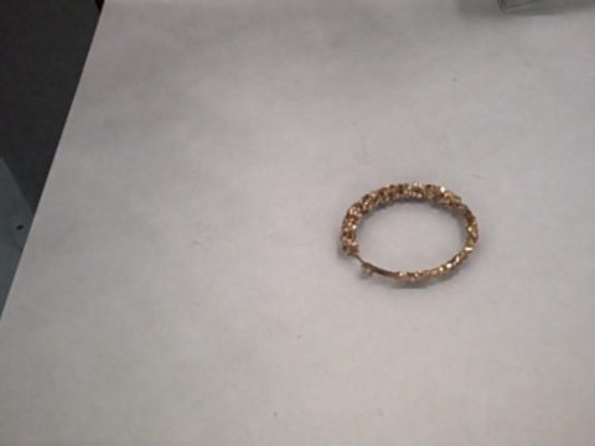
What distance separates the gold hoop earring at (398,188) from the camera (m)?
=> Roughly 0.218 m.
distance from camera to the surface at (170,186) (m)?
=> Roughly 0.249 m.
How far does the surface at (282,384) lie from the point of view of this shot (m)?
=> Roughly 0.174 m.
